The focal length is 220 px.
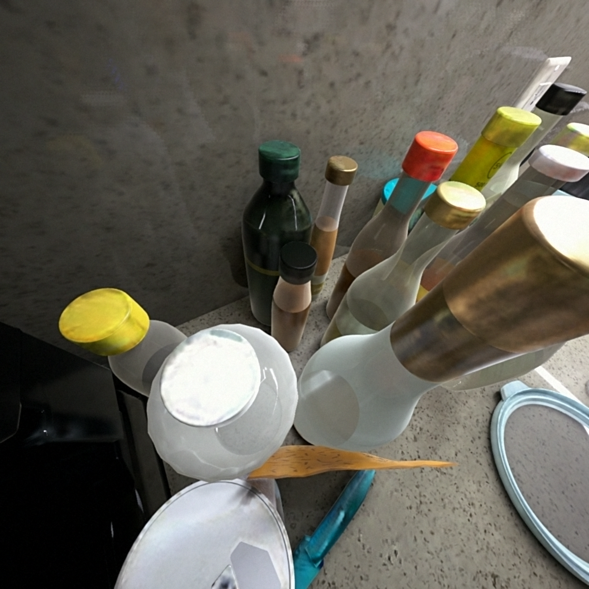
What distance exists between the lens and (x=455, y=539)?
0.23 meters

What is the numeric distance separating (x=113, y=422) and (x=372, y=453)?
26.8 cm

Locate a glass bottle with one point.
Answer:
(363, 404)

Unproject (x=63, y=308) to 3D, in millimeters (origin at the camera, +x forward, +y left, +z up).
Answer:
(209, 217, -13)

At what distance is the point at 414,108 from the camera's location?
0.25 m

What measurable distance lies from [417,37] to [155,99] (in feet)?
0.73

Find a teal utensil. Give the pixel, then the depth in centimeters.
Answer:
[329, 536], 21.1 centimeters

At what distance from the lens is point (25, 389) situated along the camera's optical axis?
0.13 m

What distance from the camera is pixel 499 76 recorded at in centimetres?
28.1

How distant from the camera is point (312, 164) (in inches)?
9.21

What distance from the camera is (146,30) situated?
0.12 m

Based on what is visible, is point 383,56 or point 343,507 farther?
point 343,507

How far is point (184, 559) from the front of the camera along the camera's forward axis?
0.370 ft

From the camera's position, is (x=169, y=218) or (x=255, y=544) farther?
(x=169, y=218)

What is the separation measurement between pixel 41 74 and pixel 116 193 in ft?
0.21

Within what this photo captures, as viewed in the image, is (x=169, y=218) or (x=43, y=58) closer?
(x=43, y=58)

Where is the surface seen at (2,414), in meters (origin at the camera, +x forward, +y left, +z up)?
(0.112, 0.147, -0.061)

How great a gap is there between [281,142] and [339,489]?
33.8 cm

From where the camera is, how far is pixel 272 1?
0.13m
